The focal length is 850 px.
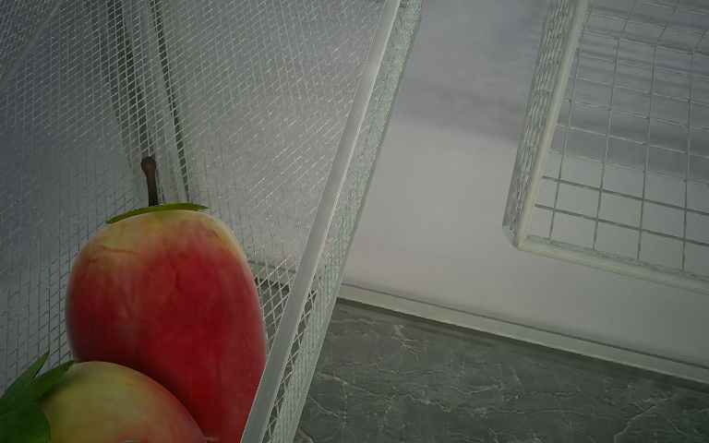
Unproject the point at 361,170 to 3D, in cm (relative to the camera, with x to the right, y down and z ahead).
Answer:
(0.2, -1.6, 26.0)

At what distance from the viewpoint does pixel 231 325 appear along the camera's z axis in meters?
0.227

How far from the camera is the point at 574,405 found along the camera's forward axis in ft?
1.825

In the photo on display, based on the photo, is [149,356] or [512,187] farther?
[512,187]

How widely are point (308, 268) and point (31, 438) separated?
2.76 inches

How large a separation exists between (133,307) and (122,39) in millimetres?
256

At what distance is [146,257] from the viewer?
0.739ft

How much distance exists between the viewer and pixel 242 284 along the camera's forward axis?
0.763 ft

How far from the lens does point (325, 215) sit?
17.3 cm

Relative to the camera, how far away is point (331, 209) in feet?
0.574

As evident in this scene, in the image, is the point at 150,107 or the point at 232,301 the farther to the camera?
the point at 150,107

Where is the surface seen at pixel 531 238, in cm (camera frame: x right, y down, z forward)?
(6.1, 0.6, 29.0)

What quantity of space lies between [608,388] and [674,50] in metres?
0.266

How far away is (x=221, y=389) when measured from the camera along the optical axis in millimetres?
225

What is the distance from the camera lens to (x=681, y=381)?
59.4cm

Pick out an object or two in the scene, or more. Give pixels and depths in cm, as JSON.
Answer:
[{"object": "white wire rack", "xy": [630, 267], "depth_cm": 25.6}, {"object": "white mesh basket", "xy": [306, 366], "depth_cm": 24.2}]

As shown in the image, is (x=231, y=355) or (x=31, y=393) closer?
(x=31, y=393)

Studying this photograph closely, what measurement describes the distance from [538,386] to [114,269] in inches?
15.66
